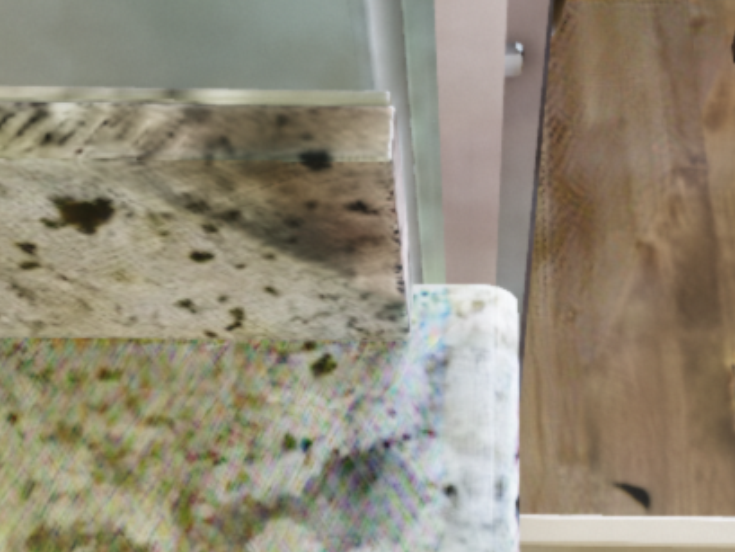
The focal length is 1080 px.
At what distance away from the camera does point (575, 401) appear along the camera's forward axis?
1.334 metres

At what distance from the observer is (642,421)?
1.312m

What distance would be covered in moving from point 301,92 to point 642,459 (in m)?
1.095

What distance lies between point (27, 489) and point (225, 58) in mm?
156

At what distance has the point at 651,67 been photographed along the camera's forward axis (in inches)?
62.80

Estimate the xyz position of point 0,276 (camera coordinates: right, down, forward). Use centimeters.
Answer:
(-10.8, 0.0, 33.9)

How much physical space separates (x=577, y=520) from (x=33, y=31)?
25.2 cm

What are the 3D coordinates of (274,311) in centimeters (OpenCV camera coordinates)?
(-2.9, 1.2, 34.9)

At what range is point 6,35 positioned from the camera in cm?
27.8

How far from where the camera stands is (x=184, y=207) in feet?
0.984

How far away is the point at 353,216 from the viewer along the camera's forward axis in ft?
0.978

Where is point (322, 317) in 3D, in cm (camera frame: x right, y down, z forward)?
(-1.4, 1.3, 35.0)

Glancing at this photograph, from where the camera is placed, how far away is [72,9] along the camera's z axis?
0.268 m

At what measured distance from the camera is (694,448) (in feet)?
4.226

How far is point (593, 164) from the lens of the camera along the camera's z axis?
1.514m

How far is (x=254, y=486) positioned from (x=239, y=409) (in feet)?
0.089
